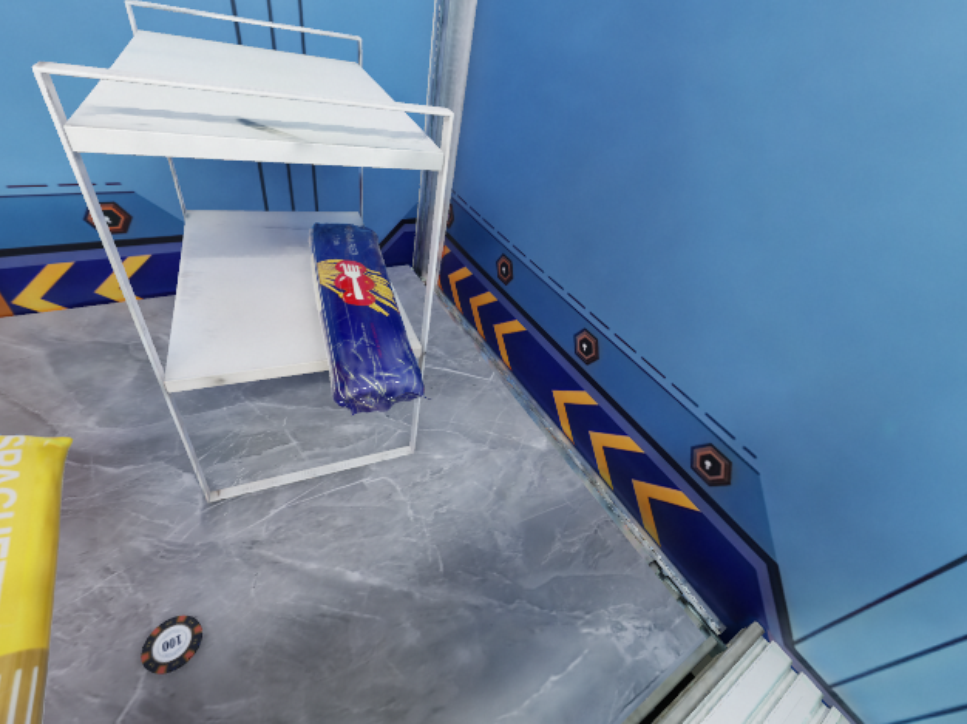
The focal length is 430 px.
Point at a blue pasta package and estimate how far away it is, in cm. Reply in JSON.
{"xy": [374, 315], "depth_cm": 35.4}
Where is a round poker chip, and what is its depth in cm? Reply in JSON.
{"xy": [172, 644], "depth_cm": 32.7}
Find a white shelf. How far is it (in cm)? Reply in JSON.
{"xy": [240, 323], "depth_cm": 37.5}
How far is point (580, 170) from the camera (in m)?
0.488
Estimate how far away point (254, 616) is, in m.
0.352
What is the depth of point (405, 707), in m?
0.327
